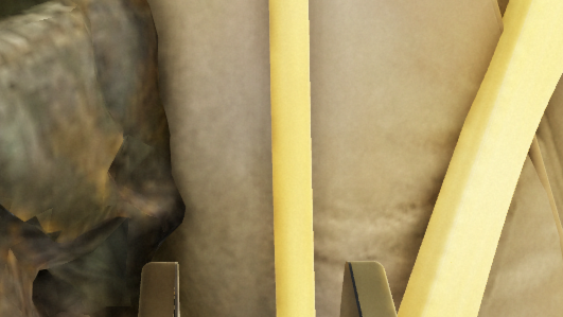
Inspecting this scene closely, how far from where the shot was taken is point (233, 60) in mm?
222

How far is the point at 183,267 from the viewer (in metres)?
0.245

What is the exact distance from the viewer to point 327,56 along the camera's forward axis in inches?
8.85

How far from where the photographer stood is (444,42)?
0.236 m

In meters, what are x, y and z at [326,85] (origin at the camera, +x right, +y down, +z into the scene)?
(0.011, -0.019, 0.226)

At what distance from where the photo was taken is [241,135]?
0.226 m

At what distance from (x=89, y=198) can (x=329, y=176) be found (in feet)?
0.224

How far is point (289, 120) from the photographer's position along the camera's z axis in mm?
197

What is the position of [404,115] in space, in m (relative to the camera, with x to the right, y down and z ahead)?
(0.032, -0.011, 0.233)

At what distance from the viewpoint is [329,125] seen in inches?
8.95

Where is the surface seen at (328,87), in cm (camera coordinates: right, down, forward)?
(1.2, -1.8, 22.6)

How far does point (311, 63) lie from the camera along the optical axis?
224 millimetres

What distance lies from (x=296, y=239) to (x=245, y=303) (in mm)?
50

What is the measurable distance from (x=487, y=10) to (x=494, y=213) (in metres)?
0.056

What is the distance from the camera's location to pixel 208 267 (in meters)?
0.239
